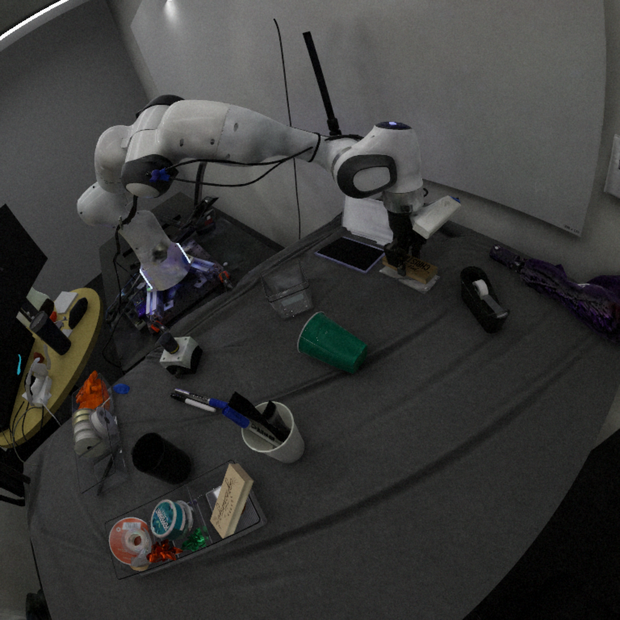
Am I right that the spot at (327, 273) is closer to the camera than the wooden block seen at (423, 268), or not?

no

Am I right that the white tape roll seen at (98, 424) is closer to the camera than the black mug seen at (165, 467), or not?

no

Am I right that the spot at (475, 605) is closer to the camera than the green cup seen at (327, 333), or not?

yes

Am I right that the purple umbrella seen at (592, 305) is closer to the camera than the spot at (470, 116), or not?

yes

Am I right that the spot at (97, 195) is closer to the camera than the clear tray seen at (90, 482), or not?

no

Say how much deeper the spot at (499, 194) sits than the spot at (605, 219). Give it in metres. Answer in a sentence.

My estimate is 0.190 meters.

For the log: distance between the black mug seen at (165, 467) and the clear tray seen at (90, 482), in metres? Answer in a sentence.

The distance is about 0.295 meters.

